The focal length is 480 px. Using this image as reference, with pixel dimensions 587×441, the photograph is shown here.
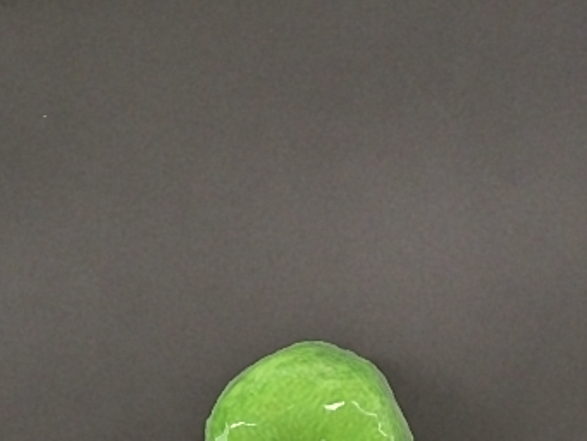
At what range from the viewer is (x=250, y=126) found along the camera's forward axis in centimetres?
24.2

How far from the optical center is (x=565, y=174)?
221mm

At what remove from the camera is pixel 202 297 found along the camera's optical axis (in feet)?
0.70

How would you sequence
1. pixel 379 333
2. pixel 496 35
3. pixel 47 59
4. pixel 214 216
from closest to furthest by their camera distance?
pixel 379 333, pixel 214 216, pixel 496 35, pixel 47 59

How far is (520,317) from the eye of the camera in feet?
0.65

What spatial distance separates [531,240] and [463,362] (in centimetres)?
6.9

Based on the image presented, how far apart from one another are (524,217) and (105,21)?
10.75 inches

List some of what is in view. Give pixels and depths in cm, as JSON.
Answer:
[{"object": "green apple", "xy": [338, 433], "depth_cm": 12.6}]

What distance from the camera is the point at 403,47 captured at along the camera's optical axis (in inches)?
9.96

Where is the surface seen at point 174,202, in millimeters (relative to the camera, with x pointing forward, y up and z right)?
(232, 10, -58)

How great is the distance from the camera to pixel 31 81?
272mm

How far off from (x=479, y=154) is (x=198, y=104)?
146mm

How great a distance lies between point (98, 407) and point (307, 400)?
0.407ft

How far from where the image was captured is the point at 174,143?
24.3 cm

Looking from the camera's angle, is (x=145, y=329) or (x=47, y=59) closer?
(x=145, y=329)

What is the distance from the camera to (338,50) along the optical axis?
25.5 cm

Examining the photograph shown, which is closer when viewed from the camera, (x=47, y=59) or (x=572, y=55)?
(x=572, y=55)

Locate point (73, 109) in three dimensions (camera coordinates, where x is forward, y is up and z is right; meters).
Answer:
(0.259, 0.070, -0.128)
